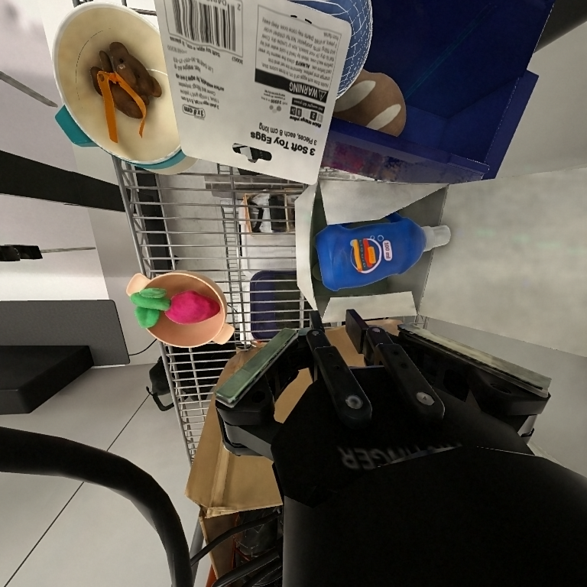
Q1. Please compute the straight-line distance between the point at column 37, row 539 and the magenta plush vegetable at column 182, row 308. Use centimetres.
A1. About 84 cm.

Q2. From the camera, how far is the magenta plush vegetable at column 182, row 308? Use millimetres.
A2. That's 267 mm.

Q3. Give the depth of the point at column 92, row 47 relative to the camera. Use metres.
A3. The point at column 92, row 47 sits about 0.19 m away.

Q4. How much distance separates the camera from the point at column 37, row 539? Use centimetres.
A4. Its depth is about 49 cm.

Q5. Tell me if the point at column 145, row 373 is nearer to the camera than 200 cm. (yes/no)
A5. Yes

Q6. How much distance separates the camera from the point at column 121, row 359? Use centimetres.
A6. Approximately 111 cm.

